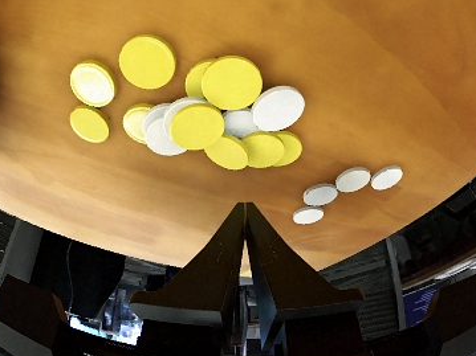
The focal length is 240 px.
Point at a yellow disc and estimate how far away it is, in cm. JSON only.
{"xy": [231, 77], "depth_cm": 10.6}
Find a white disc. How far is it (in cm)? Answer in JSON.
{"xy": [162, 140], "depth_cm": 12.9}
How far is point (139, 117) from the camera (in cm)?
12.6
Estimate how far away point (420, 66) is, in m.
0.10
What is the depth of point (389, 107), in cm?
12.6
